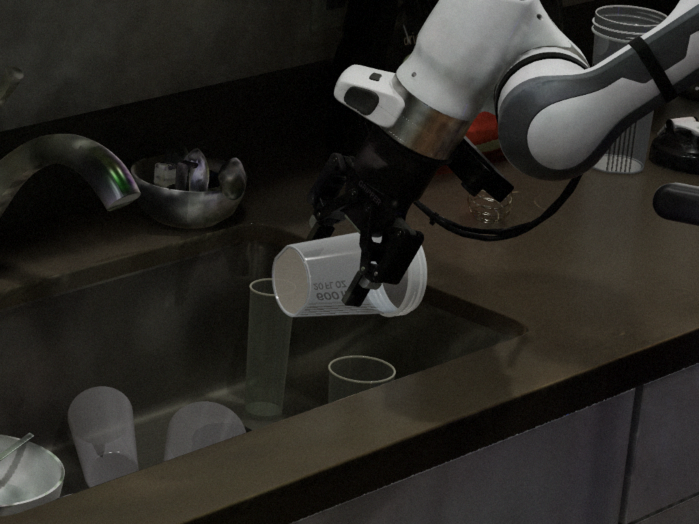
In this image, the depth of the silver wire whisk ball located at 502,207 is roughly 3.03 m.
In this image, the depth of the translucent container located at 102,418 is roughly 2.79 m.
In this image, the depth of the spot at pixel 606,258 is roughly 2.98 m.
In this image, the depth of the tumbler located at 266,385 is roughly 2.96 m.
In this image, the depth of the spot at pixel 549,63 is roughly 2.55 m.
